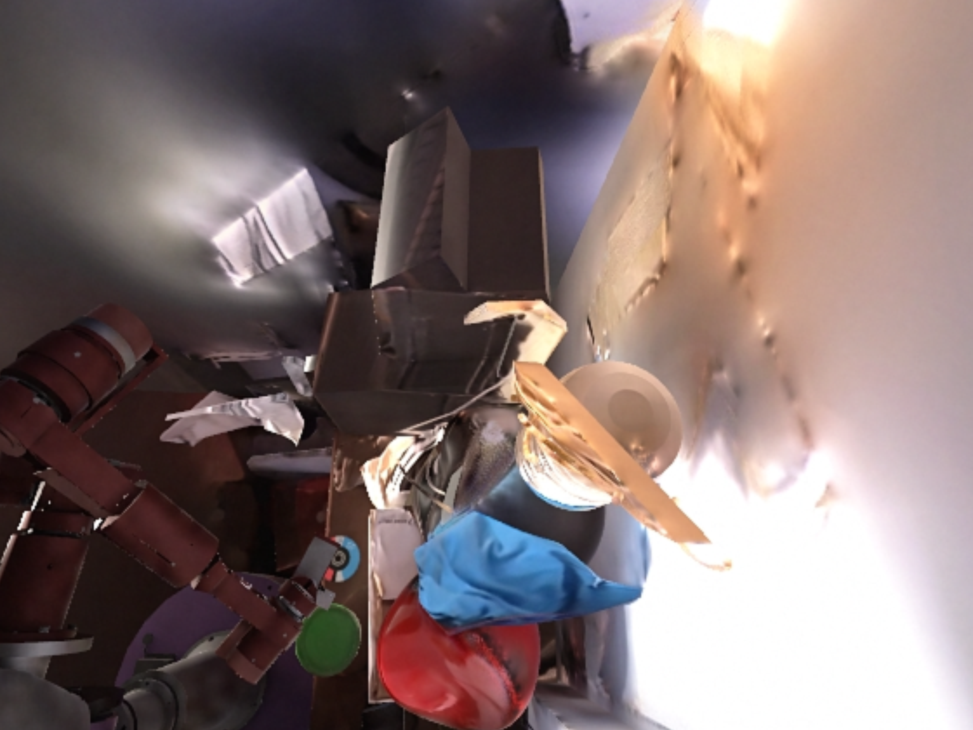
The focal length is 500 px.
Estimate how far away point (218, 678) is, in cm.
117.9
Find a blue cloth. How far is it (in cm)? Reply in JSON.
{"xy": [520, 572], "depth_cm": 69.1}
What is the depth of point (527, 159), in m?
0.73
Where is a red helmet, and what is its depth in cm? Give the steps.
Pixel: (483, 699)
Edge pixels: (380, 629), (533, 694)
Apparent span = √((533 - 380)² + (694 - 629)²) = 166 px
Actual span ≈ 24.1 cm
Depth = focal length × actual span / apparent span = 500 × 24.1 / 166 = 72.6 cm
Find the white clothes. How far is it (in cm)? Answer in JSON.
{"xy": [275, 412], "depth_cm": 98.1}
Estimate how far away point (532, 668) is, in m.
0.72
